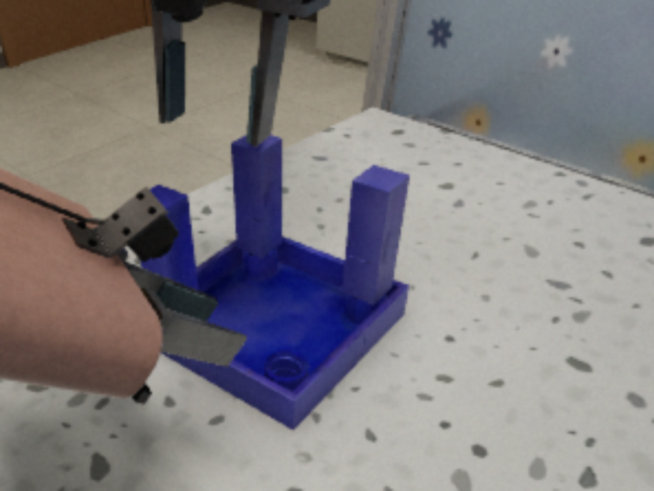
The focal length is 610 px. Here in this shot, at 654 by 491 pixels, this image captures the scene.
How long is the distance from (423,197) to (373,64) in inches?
13.90

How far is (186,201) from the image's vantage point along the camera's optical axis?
433 mm

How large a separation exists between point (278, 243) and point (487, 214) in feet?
0.796

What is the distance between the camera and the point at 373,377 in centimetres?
47.3

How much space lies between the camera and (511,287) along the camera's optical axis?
1.902 ft

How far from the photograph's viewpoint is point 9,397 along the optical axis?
430 millimetres

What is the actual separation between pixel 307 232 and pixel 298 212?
41mm

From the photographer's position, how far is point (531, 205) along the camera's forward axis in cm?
70.3

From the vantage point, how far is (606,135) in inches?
32.95

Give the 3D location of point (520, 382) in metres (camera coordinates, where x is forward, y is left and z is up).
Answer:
(0.479, -0.143, -0.106)

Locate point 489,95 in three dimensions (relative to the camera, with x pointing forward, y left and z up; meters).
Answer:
(0.921, -0.210, 0.193)

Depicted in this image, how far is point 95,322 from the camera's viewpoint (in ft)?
0.747

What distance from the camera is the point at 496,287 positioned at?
0.579 metres

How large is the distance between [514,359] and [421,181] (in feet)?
0.965
